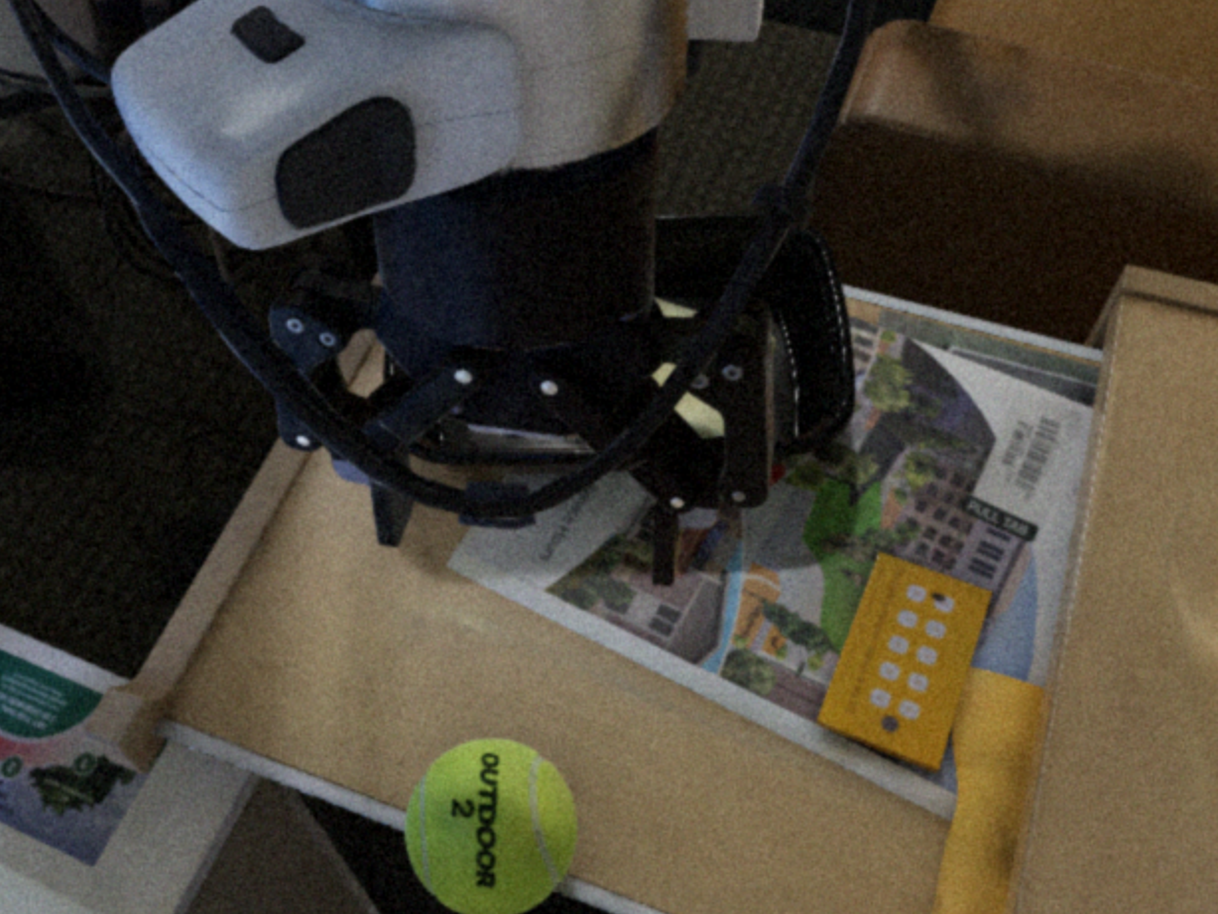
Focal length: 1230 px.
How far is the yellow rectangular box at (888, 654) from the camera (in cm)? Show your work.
True span ≈ 5.1 cm
Edge pixels: (847, 640), (963, 682)
Apparent span = √((963 − 847)² + (682 − 640)²) = 123 px
Distance from the camera = focal length × true span / apparent span = 1230 × 5.1 / 123 = 51.0 cm
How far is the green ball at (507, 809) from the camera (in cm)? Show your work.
True span ≈ 6.4 cm
Edge pixels: (434, 895), (549, 761)
Apparent span = √((549 − 434)² + (895 − 761)²) = 177 px
Distance from the camera = focal length × true span / apparent span = 1230 × 6.4 / 177 = 44.5 cm
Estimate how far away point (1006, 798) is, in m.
0.497
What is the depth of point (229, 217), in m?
0.242
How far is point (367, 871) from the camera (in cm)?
118.9
